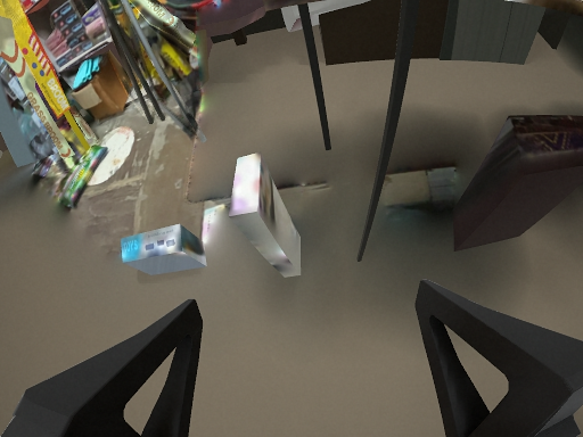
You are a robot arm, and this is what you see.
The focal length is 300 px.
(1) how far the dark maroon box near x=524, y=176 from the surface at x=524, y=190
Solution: 74 millimetres.
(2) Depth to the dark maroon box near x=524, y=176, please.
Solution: 419 millimetres.
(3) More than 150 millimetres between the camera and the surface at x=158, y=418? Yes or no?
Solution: No.
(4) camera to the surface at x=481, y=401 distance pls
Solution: 74 millimetres.
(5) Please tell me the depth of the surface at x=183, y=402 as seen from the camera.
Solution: 86 millimetres.
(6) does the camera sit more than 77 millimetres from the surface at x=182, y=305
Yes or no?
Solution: Yes.
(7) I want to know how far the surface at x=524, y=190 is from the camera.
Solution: 471 millimetres.
